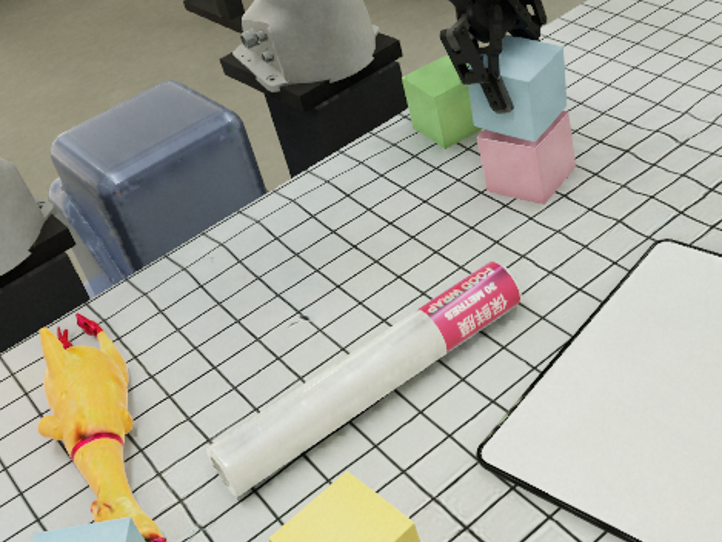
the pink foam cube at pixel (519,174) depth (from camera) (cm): 102
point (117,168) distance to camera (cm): 123
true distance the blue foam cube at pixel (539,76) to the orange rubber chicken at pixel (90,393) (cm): 50
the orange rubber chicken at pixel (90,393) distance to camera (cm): 88
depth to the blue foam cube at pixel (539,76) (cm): 95
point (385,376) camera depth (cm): 84
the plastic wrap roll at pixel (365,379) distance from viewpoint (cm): 84
